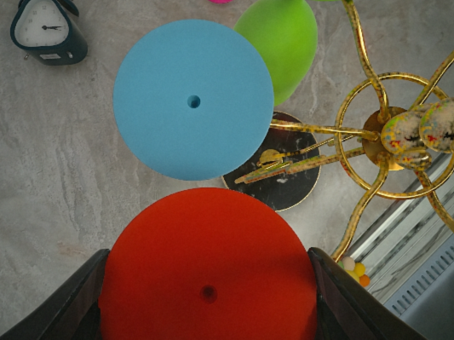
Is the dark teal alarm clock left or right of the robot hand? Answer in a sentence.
Measured against the claw, the dark teal alarm clock lies left.
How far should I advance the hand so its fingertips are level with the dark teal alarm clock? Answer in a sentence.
Looking down the gripper's axis, the fingertips are behind the dark teal alarm clock by 364mm.
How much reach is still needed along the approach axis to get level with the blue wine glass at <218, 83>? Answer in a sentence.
The along-axis distance from the fingertips to the blue wine glass at <218, 83> works out to 64mm.
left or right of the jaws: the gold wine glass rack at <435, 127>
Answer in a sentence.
For alignment with the gold wine glass rack, the direction of travel is right.
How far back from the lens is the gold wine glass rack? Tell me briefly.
The gold wine glass rack sits 109mm from the camera.
